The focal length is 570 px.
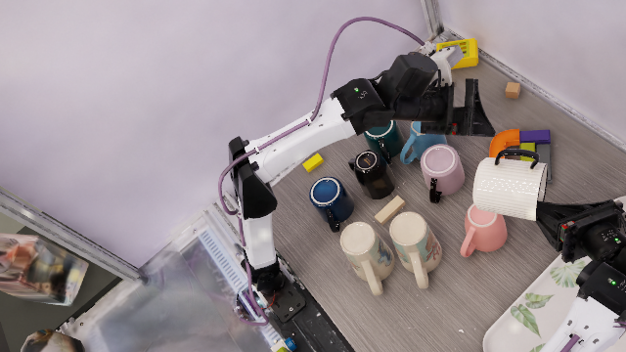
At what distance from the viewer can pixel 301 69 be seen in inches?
55.61

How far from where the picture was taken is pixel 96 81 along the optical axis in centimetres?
111.3

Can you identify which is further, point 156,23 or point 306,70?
point 306,70

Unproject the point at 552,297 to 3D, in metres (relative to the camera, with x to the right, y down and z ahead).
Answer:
(0.465, 0.237, 1.114)

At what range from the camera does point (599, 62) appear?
3.697 ft

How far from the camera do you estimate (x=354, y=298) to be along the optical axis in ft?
4.127

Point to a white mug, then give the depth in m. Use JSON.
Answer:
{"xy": [509, 181], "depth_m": 0.865}

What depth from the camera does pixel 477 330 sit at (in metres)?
1.137

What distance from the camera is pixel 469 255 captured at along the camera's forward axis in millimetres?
1200

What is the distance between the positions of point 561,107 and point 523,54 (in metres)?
0.154

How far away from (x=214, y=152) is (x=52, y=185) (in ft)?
1.244

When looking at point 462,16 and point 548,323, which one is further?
point 462,16

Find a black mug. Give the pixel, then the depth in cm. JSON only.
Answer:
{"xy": [372, 163], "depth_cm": 128.3}

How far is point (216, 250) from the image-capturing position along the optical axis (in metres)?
1.438

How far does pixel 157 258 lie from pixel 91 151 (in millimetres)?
395

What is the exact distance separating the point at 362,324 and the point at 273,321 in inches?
8.14

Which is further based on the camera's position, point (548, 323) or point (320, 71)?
point (320, 71)

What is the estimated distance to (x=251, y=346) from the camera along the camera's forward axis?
128.0 centimetres

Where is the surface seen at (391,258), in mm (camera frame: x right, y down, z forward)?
(171, 180, 1248)

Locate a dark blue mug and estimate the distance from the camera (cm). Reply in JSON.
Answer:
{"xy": [326, 203], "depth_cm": 130.0}

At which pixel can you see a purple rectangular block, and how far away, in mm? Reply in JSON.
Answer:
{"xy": [534, 134], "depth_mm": 1276}

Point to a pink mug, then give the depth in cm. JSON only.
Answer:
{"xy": [491, 236], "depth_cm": 114.8}
